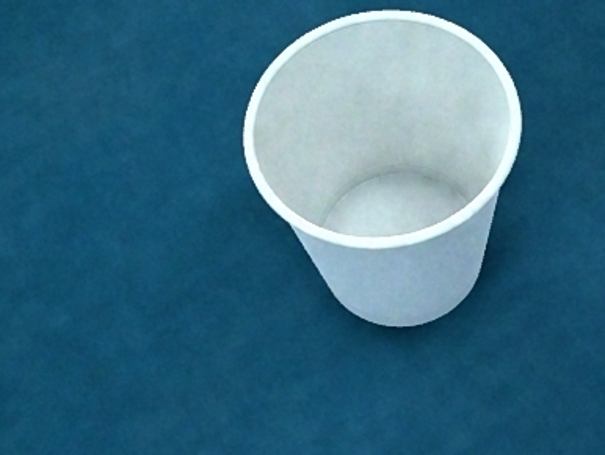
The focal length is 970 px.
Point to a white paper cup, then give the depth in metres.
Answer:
(381, 193), 0.335 metres

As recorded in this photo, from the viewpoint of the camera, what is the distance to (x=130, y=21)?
0.394m

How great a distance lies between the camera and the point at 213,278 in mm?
337

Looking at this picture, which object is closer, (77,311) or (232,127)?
(77,311)

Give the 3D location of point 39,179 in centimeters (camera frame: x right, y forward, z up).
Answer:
(-9.8, 36.7, 1.8)

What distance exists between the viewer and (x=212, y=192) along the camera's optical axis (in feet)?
1.156

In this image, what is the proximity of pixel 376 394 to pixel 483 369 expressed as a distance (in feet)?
0.114

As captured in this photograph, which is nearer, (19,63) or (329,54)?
(329,54)

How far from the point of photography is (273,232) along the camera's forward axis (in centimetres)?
34.1

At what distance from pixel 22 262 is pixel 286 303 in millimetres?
98

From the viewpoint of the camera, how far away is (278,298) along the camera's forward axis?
32.9cm

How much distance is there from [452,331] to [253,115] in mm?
102

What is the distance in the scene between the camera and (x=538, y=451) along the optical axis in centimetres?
29.3

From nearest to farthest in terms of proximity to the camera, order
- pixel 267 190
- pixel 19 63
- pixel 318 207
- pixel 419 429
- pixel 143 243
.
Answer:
pixel 267 190, pixel 419 429, pixel 318 207, pixel 143 243, pixel 19 63

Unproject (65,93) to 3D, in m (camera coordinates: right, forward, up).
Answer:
(-0.092, 0.383, 0.052)

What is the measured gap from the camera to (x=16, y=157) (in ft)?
1.224

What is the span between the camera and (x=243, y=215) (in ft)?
1.135

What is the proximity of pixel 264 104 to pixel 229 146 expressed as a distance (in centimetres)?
9.1
